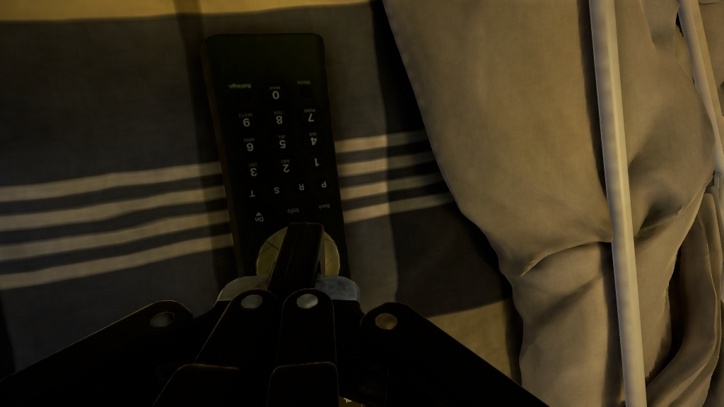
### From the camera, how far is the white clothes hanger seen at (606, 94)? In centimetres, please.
13.5 cm.

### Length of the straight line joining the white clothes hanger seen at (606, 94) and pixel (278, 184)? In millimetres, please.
124 mm.

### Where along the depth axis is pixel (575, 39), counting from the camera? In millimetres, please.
139 mm.

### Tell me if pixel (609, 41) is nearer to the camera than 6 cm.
No.

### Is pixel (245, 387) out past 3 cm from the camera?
Yes.

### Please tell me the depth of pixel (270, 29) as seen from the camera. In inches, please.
6.5 in.

